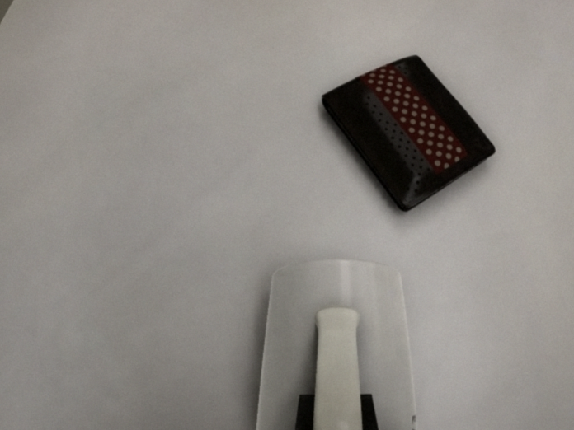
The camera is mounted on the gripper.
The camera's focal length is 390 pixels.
To aim the arm at the dark wallet seen at (421,151), jog it 2.4 inches to the right and 3.7 inches up.
Ignoring sideways offset, the dark wallet seen at (421,151) is ahead of the fingertips along the gripper's axis by 5.6 inches.
